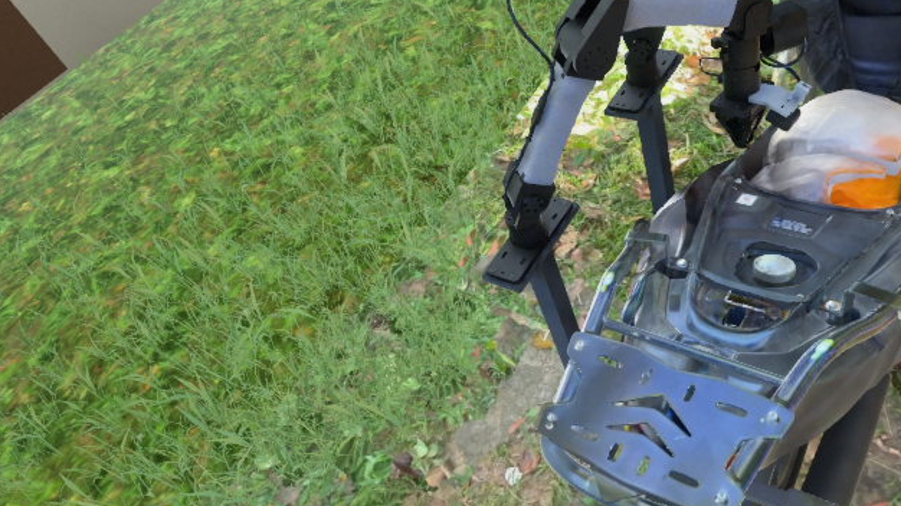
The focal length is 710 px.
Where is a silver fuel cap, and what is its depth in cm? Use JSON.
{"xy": [767, 269], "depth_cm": 108.2}
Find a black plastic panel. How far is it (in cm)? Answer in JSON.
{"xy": [759, 220], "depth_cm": 119.2}
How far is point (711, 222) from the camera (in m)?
1.19
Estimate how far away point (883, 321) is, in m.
0.89
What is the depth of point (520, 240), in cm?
122.7
